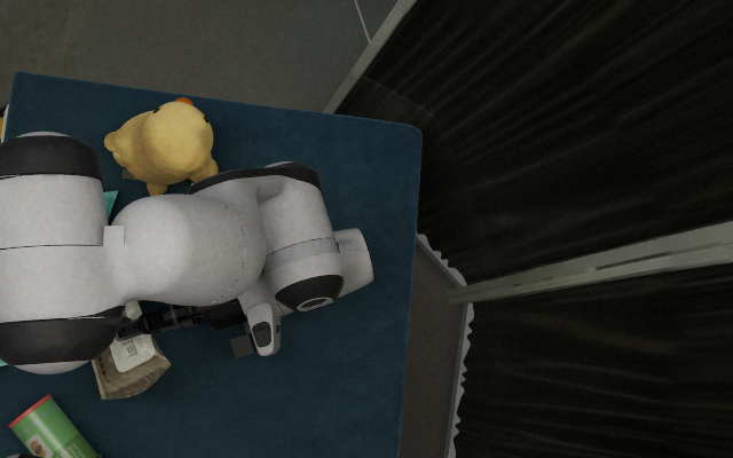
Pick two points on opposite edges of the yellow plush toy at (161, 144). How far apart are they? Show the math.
Physical size ≈ 10.4 cm
Edges: (147, 112), (177, 181)
Size in pixels = √((177 - 147)² + (181 - 112)²) = 75 px
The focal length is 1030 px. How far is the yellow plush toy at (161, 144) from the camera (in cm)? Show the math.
Depth = focal length × physical size / size in pixels = 1030 × 10.4 / 75 = 142.8 cm
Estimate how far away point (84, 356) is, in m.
0.914
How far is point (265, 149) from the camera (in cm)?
155.1
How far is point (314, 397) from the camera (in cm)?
151.4
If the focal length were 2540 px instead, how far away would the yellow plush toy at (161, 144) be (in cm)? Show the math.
Depth = focal length × physical size / size in pixels = 2540 × 10.4 / 75 = 352.2 cm
